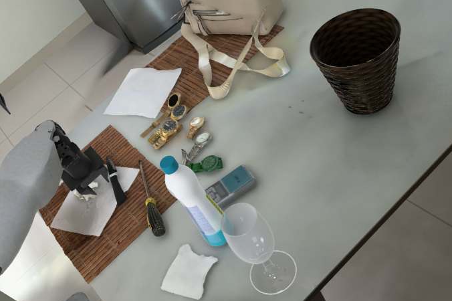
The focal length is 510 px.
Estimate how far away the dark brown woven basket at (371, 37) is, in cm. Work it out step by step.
Real size ~ 21.5 cm
Edge pixels: (348, 110), (358, 9)
Size in the image = sqrt((358 - 348)**2 + (110 - 9)**2) = 101 px
Distance = focal length * real size / size in the image = 510 * 21.5 / 101 = 108.6 cm
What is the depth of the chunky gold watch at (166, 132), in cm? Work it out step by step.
Real size ~ 9.3 cm
Edge pixels: (153, 146), (177, 121)
Size in the image = sqrt((177 - 153)**2 + (146 - 121)**2) = 35 px
Distance = focal length * real size / size in the image = 510 * 9.3 / 35 = 135.5 cm
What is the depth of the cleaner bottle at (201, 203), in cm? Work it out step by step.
Real size ~ 5.4 cm
Edge pixels: (188, 214), (210, 197)
Size in the image = sqrt((210 - 188)**2 + (214 - 197)**2) = 28 px
Distance = focal length * real size / size in the image = 510 * 5.4 / 28 = 98.4 cm
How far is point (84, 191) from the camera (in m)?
1.198
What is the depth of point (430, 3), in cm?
126.2
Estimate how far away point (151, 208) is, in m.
1.190
